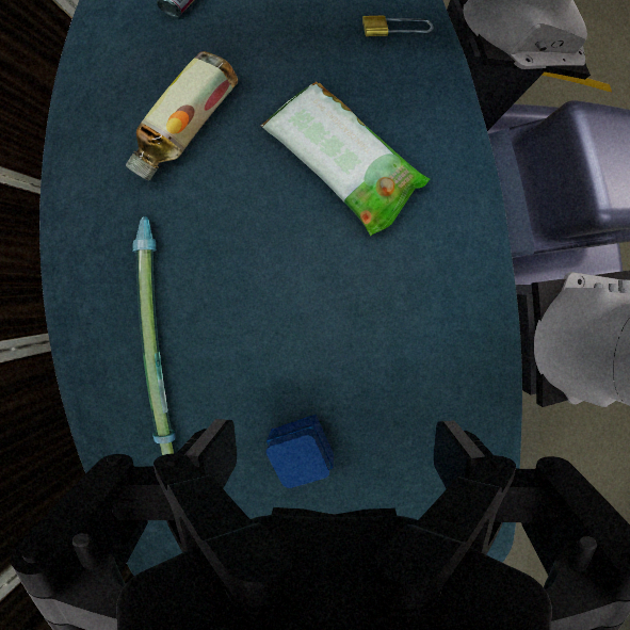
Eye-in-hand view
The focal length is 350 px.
### Give me the direct distance from the drink bottle seen at (182, 106) to the blue block seen at (302, 441). A rough figure will do.
Roughly 42 centimetres.

### Depth of the drink bottle seen at (182, 106) from the viewer? A rough figure will do.
Roughly 35 centimetres.

### Depth-wise, point (566, 134) or point (575, 486): which comes first?
Point (575, 486).

### I want to know how far the yellow padlock seen at (380, 23) is from point (555, 171). A rough figure will do.
Roughly 35 centimetres.

### Does the blue block seen at (302, 441) lie beyond 54 centimetres of the camera?
No.

### Calculate the distance from point (566, 134) to point (533, 295). A rough figure will do.
Roughly 26 centimetres.

